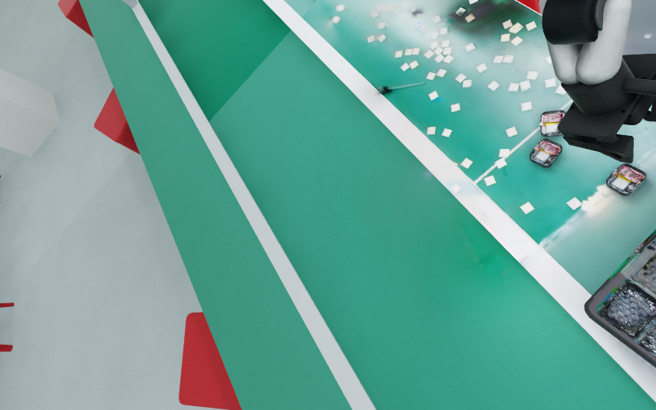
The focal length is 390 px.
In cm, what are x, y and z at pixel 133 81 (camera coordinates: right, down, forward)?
(-70.8, -44.8, 143.7)

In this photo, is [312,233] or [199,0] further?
[199,0]

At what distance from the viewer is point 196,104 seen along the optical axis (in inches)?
47.35

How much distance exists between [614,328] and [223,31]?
1234 mm

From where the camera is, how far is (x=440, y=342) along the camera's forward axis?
67.4 centimetres

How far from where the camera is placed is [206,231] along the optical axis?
103.5cm

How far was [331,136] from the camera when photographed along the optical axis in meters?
0.915

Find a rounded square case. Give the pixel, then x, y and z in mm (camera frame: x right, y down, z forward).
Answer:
[621,180], at (446, -38, 602)

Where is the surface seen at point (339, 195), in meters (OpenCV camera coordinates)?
(0.025, -0.021, 0.859)

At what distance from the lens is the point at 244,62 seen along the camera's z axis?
1.148 meters

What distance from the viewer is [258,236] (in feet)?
3.074

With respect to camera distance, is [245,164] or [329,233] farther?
[245,164]

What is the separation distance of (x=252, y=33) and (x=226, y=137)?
0.330 m

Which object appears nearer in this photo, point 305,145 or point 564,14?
point 564,14

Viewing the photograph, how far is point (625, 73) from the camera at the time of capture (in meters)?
0.408

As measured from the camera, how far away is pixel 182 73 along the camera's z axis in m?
1.294

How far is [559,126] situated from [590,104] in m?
0.047

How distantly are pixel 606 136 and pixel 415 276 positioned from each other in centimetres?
39.1
